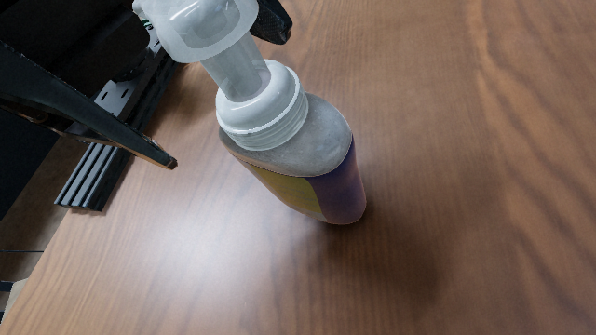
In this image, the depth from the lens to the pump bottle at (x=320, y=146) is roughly 117 millimeters.
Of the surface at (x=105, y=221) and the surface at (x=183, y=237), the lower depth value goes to the surface at (x=183, y=237).
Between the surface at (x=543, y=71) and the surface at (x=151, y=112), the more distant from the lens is the surface at (x=151, y=112).
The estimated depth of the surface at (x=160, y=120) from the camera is 349 millimeters.
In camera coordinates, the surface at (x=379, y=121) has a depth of 237 millimeters.
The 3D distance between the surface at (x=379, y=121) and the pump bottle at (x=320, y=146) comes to 140 millimeters.
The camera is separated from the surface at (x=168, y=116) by 348 millimeters.
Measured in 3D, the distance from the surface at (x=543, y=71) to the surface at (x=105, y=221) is 448 millimeters.
